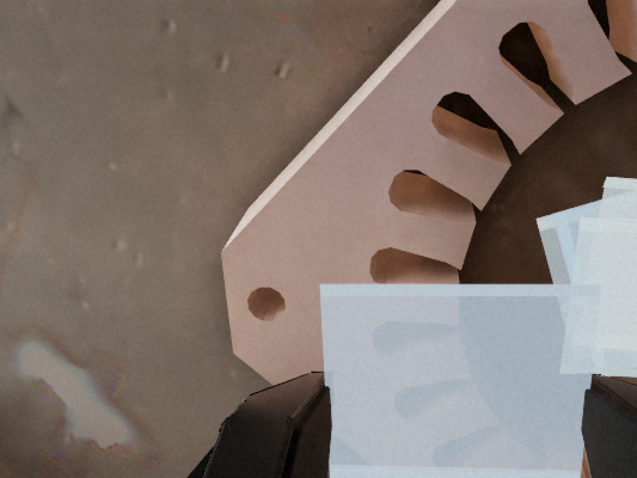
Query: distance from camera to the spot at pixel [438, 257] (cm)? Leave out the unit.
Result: 11.7
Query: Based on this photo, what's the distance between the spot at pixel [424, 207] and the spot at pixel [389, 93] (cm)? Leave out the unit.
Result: 2.1
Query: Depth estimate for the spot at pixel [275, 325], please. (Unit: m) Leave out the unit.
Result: 0.126
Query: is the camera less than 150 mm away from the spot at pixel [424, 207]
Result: yes
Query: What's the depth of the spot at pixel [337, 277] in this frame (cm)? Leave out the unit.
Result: 12.1
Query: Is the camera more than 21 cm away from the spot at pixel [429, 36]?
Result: no
